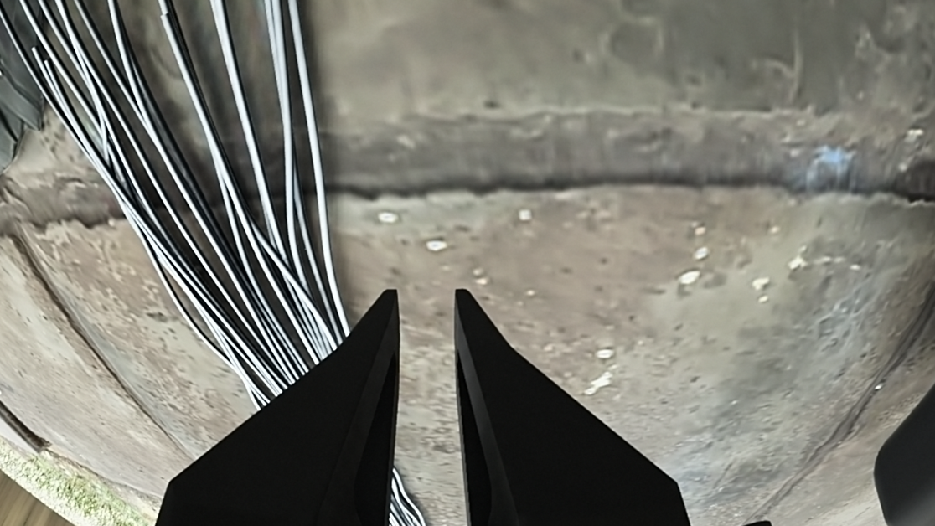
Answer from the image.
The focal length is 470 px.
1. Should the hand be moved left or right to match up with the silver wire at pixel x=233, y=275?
left
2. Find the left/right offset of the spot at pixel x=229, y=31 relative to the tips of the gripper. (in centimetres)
left by 6.6 cm
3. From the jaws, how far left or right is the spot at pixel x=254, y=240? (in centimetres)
left by 7.4 cm
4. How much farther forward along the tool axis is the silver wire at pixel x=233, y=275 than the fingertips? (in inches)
3.1 in
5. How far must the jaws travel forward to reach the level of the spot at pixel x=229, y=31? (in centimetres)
6.7 cm
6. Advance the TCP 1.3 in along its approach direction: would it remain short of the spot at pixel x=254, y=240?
yes
